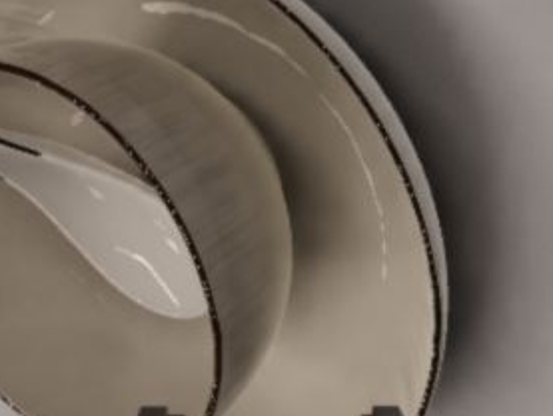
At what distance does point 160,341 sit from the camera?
39.3cm

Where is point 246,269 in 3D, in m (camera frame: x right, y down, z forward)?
(-0.007, 0.015, 0.317)

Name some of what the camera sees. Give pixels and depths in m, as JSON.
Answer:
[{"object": "white ceramic spoon", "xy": [124, 223], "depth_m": 0.385}]

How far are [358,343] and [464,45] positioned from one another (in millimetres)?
96

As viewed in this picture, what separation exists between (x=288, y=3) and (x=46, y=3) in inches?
3.99

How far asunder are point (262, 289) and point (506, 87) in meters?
0.08

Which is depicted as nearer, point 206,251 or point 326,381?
point 206,251

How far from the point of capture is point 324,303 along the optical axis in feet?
1.27

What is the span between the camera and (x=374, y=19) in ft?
1.14

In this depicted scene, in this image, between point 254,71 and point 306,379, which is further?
point 306,379

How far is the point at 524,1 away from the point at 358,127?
0.184ft

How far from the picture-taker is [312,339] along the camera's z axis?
1.300 ft

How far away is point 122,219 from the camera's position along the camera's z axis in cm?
38.4

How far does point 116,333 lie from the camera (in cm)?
39.8

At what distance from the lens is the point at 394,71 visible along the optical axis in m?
0.35

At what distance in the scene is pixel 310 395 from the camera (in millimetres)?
403

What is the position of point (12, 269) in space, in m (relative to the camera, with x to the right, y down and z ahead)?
(-0.079, 0.018, 0.398)

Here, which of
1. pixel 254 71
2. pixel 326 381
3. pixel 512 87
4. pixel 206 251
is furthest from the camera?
pixel 326 381
